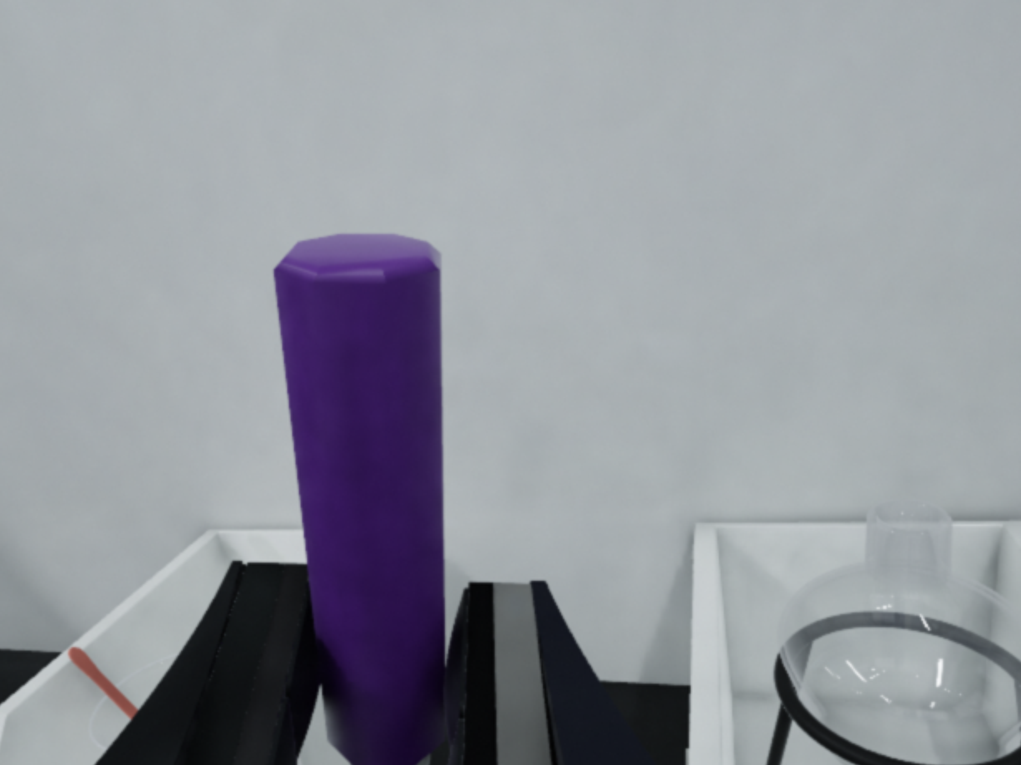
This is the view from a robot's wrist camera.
i need the depth for the clear glass flask
Answer in centimetres.
Approx. 20.7 cm.
How wide should I open the fingers to get around the clear glass flask? Answer in centimetres.
Approx. 6.7 cm.
